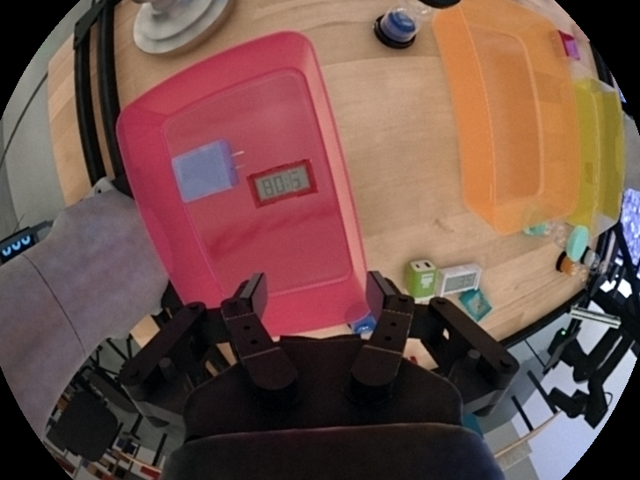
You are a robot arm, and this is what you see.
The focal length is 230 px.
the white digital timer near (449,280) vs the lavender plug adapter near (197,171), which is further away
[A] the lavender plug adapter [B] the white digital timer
B
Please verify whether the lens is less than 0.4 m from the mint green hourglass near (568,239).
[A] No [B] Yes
B
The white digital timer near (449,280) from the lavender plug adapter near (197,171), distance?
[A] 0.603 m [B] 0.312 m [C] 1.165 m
B
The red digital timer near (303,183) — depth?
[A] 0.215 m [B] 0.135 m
A
